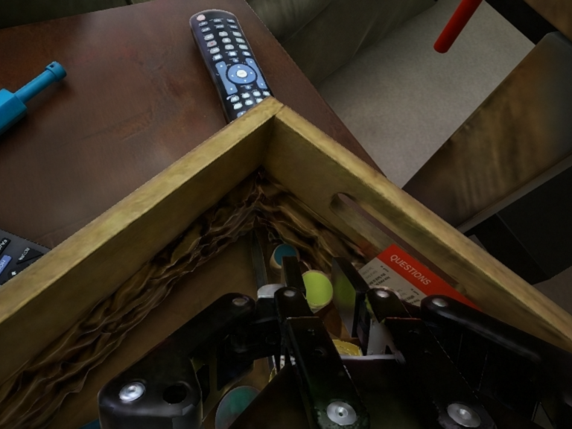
- the black tv remote located at (214, 33)/the spot at pixel (433, 325) closer to camera: the spot at pixel (433, 325)
- lens-to-spot at pixel (139, 71) distance: 319 millimeters
- the spot at pixel (195, 90) farther than the spot at pixel (62, 260) by: 206 millimeters
- further back: the spot at pixel (225, 62) or the spot at pixel (386, 133): the spot at pixel (386, 133)
- the spot at pixel (326, 126) camera depth: 335 millimeters
